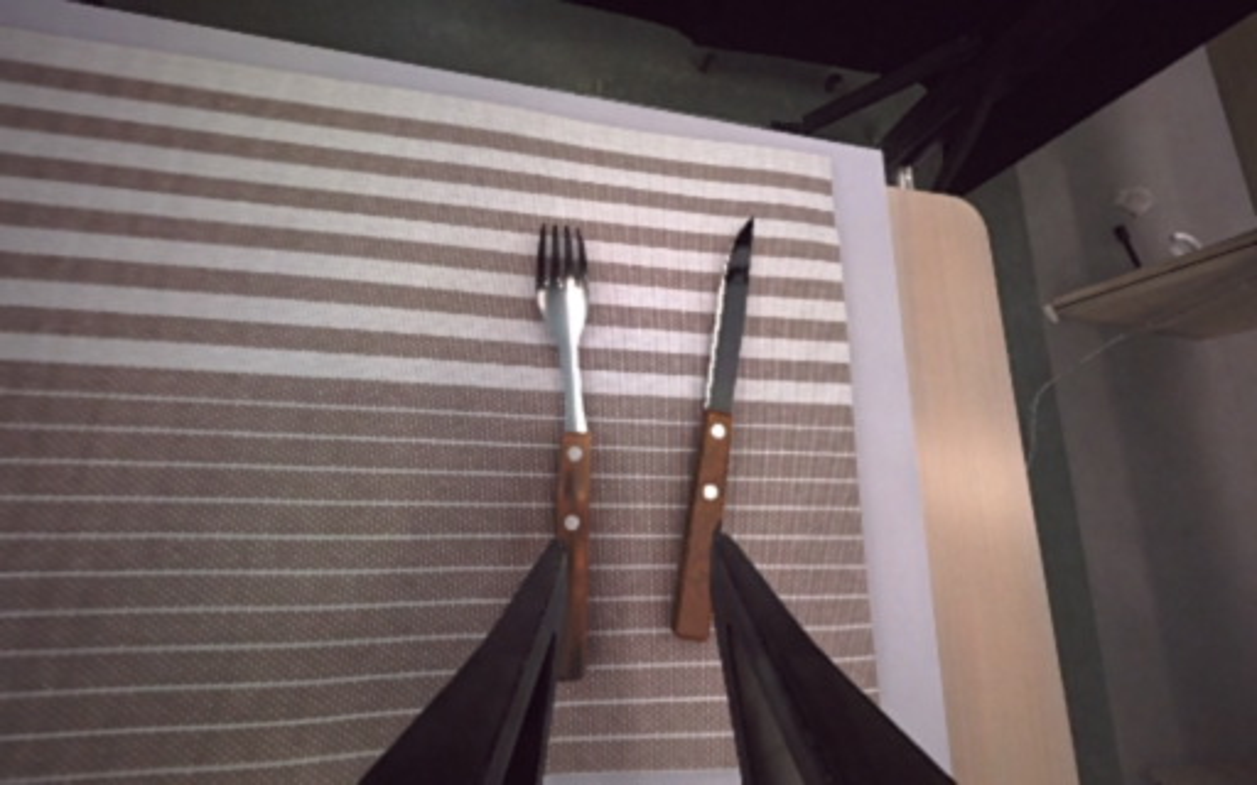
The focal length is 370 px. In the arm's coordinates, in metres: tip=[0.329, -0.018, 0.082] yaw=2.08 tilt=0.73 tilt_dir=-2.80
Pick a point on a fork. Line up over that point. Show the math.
Fork: pixel (575, 489)
Spot straight below the gripper: (610, 514)
Offset right in the image: about -0.015 m
Offset up in the image: about 0.012 m
Image right, in the arm's axes = (cos(yaw), sin(yaw)) = (cos(2.08), sin(2.08)) = (-0.487, 0.873)
Image up, in the arm's axes = (-sin(yaw), cos(yaw)) = (-0.873, -0.487)
Move = offset right * image right + offset up * image up = -0.015 * (-0.487, 0.873) + 0.012 * (-0.873, -0.487) = (-0.003, -0.019) m
Target = tip + move = (0.329, -0.018) + (-0.003, -0.019) = (0.326, -0.037) m
Distance to move = sqrt((-0.003)^2 + (-0.019)^2) = 0.019 m
Lined up before moving (within 0.02 m)? 0.019 < 0.02, so yes
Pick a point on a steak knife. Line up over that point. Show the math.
Steak knife: pixel (696, 570)
Spot straight below the gripper: (610, 514)
Offset right in the image: about 0.036 m
Offset up in the image: about -0.022 m
Image right, in the arm's axes = (cos(yaw), sin(yaw)) = (cos(2.08), sin(2.08)) = (-0.487, 0.873)
Image up, in the arm's axes = (-sin(yaw), cos(yaw)) = (-0.873, -0.487)
Move = offset right * image right + offset up * image up = 0.036 * (-0.487, 0.873) + (-0.022) * (-0.873, -0.487) = (0.002, 0.042) m
Target = tip + move = (0.329, -0.018) + (0.002, 0.042) = (0.331, 0.024) m
Distance to move = sqrt(0.002^2 + 0.042^2) = 0.042 m
Lined up before moving (within 0.02 m)? 0.042 >= 0.02, so no
